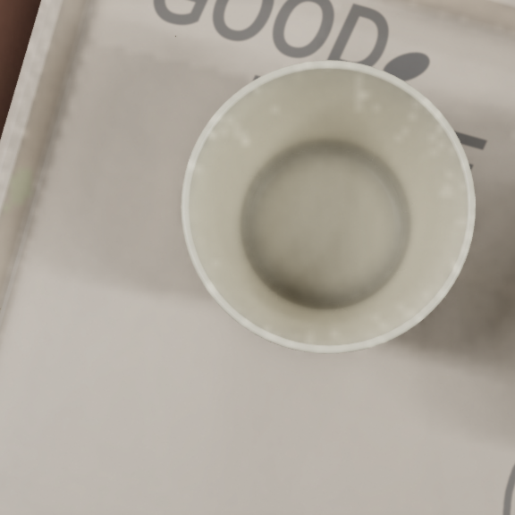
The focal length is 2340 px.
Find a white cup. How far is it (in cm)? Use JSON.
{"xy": [277, 173], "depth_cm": 69.9}
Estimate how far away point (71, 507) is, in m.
0.70
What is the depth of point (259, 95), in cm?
63.0
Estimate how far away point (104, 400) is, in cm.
70.2
